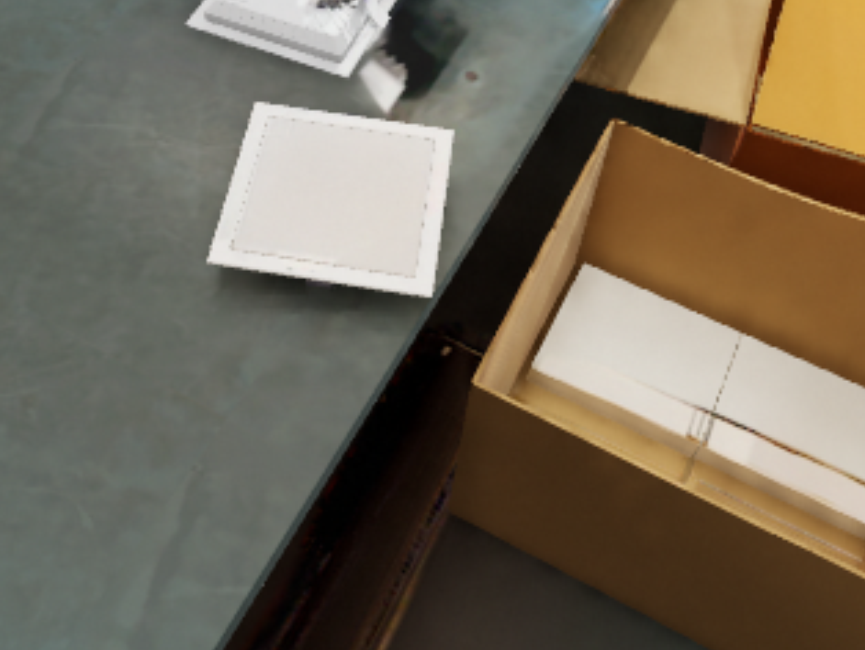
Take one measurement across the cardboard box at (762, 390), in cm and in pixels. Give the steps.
Physical span ~ 45.3 cm
Edge pixels: (680, 633), (827, 203)
Span in the image = sqrt((827 - 680)**2 + (633 - 203)**2) = 454 px
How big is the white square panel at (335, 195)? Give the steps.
Physical span ~ 12.0 cm
Edge pixels: (251, 182), (424, 209)
Span in the image = sqrt((424 - 251)**2 + (209 - 182)**2) = 175 px
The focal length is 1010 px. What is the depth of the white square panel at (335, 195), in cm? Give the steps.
Distance = focal length * physical span / span in the image = 1010 * 12.0 / 175 = 69.3 cm
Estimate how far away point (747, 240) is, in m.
1.104
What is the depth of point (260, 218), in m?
0.676
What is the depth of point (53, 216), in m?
0.714
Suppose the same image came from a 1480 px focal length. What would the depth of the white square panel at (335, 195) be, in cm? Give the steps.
Distance = focal length * physical span / span in the image = 1480 * 12.0 / 175 = 101.5 cm
